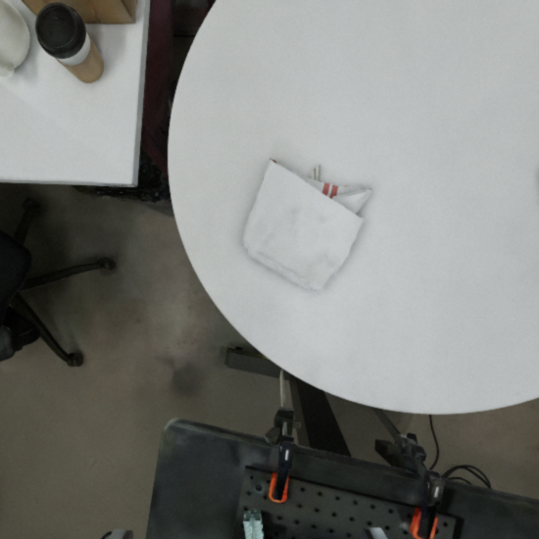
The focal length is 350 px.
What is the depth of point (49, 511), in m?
1.514
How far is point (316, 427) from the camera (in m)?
0.775
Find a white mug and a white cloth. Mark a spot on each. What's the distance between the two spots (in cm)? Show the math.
White mug: pixel (2, 43), depth ≈ 60.5 cm
White cloth: pixel (306, 210), depth ≈ 58.7 cm
Difference across the image ≈ 59.8 cm
Depth difference = 60.5 - 58.7 = 1.8 cm
Distance = √(difference across the image² + depth difference²) = √(59.8² + 1.8²) = 59.8 cm
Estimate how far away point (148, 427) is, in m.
1.447
